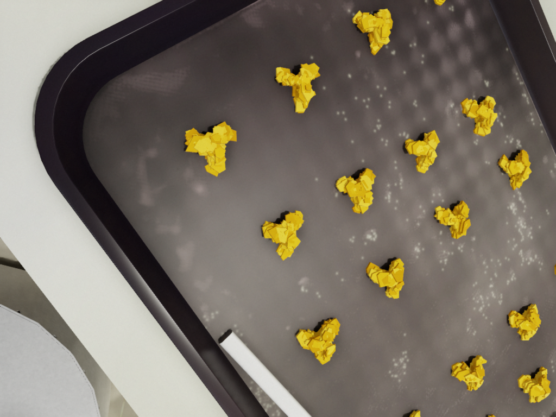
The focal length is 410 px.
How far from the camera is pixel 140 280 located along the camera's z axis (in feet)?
0.65

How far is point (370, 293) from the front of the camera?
0.26m

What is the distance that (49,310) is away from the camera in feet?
2.25

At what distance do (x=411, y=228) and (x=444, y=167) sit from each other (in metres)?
0.05

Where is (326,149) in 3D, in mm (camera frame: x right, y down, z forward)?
(29, -36, 247)

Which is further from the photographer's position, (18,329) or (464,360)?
(18,329)

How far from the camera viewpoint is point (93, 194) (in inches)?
7.73

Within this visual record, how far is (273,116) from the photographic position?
9.26 inches

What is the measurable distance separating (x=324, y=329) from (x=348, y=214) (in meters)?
0.07

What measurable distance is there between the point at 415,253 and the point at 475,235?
5.1 cm

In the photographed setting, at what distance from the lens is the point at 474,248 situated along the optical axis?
28.6 centimetres

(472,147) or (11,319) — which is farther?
(11,319)

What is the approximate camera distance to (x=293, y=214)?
236 mm

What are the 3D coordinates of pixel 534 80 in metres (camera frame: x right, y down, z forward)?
(0.180, -0.090, 0.290)

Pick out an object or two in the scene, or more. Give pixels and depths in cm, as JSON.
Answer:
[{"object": "small white strip", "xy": [290, 408], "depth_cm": 24.1}]

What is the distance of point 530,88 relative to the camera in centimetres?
29.4

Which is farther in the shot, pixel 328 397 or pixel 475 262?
pixel 475 262

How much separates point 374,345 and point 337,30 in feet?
0.65
